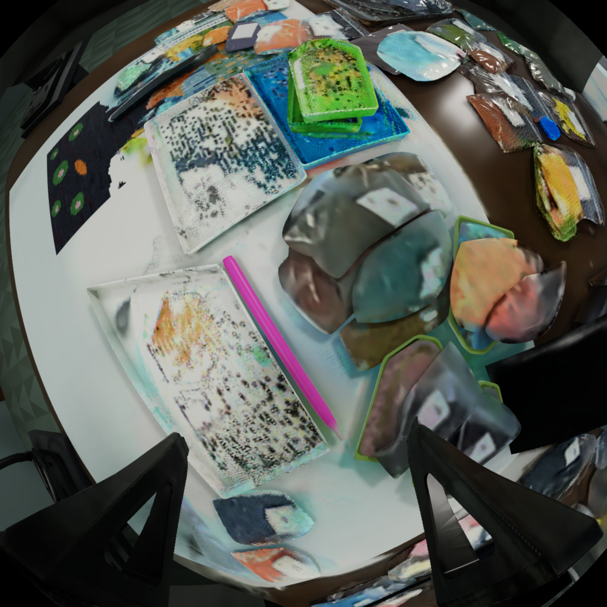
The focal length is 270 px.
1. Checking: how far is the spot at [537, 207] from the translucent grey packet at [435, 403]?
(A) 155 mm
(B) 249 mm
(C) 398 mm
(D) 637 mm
(A)
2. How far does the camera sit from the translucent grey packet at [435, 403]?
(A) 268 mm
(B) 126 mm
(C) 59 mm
(B)
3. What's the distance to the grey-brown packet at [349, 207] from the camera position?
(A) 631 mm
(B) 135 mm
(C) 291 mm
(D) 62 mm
(B)
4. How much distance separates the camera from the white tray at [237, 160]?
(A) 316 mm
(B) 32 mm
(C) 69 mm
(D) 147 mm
(D)
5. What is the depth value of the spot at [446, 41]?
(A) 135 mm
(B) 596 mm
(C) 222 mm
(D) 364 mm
(A)
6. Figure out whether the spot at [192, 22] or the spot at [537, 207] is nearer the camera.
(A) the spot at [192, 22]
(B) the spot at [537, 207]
(B)
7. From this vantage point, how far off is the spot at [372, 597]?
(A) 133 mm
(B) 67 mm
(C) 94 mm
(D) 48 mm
(A)
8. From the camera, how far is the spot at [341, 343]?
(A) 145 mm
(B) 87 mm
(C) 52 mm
(A)
